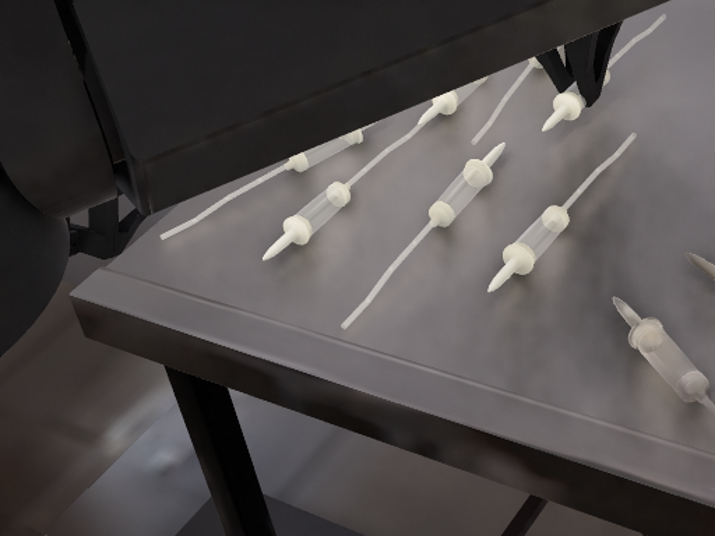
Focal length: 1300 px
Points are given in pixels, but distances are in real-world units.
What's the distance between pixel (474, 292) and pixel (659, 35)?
282 millimetres.

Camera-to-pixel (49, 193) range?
320 millimetres.

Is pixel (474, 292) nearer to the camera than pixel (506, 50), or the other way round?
Pixel (506, 50).

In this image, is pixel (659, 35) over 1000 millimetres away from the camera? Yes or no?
No.

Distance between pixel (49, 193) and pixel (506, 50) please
127 millimetres.

